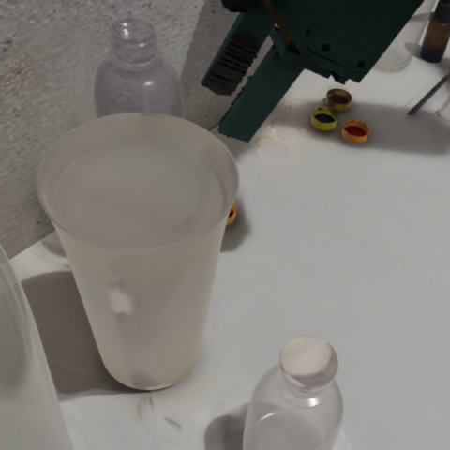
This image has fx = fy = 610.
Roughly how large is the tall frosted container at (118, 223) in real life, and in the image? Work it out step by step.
Real span ~ 15.4 cm
Opposite edges: (111, 115), (202, 345)
Span in the image = sqrt((202 - 111)**2 + (345 - 115)**2) = 247 px
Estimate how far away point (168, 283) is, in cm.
30.5
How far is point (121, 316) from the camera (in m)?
0.326
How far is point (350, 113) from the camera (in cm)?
63.6
